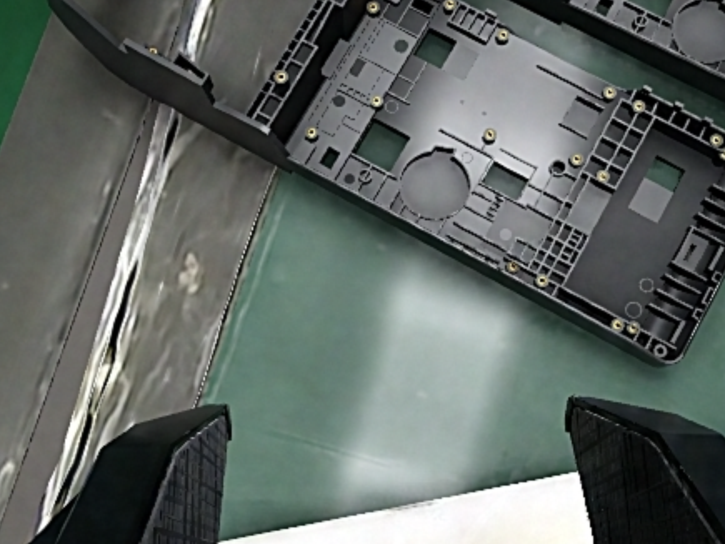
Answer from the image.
how far left-right is the black plastic housing at 644,254 relative to the hand
I need it in centimeters. Answer: 8.3 cm right
how far left-right is the spot at pixel 599,219 relative to the hand
I need it in centimeters. Answer: 7.0 cm right
In the direction the gripper is pointing, how far off is the black plastic housing at 644,254, in centimeters? Answer: 13.2 cm
